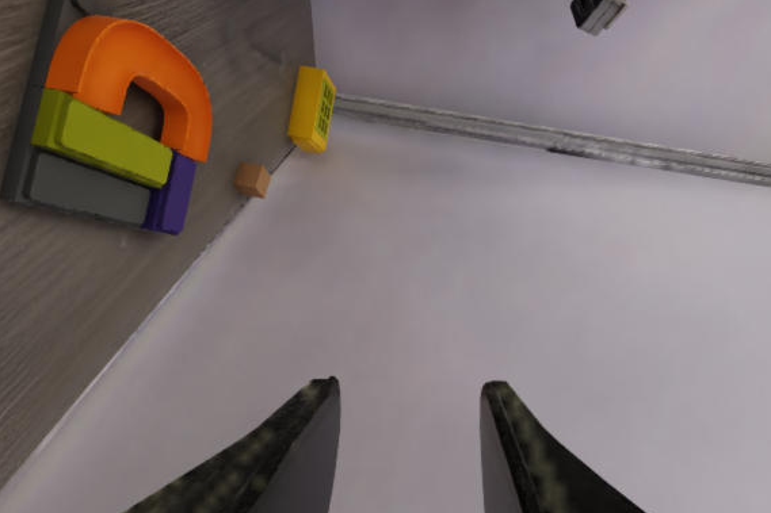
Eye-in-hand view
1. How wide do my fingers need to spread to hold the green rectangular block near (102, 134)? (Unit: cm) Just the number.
3
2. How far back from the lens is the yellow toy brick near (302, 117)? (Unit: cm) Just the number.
59
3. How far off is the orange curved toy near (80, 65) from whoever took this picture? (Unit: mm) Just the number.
243
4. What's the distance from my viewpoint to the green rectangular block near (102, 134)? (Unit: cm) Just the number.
27
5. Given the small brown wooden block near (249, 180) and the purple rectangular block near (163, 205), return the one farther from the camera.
small brown wooden block
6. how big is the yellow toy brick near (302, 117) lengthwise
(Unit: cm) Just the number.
11
